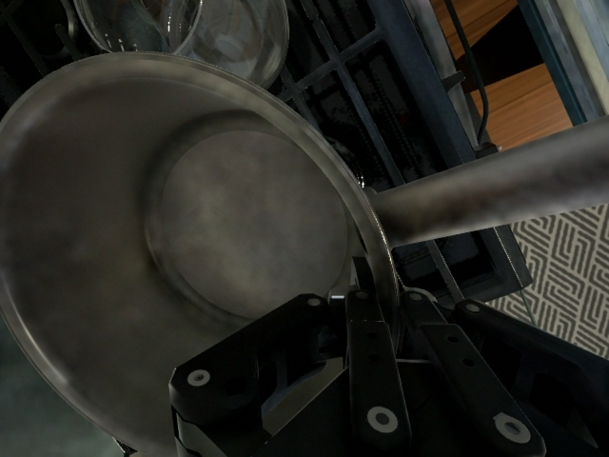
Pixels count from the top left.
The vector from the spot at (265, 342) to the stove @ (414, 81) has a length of 31 cm.
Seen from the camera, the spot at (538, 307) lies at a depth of 127 cm.
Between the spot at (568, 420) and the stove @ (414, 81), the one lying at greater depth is the stove @ (414, 81).
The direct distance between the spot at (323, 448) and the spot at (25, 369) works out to 49 cm.
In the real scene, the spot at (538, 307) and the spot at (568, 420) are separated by 146 cm, point to point.
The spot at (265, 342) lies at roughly 10 cm from the camera.
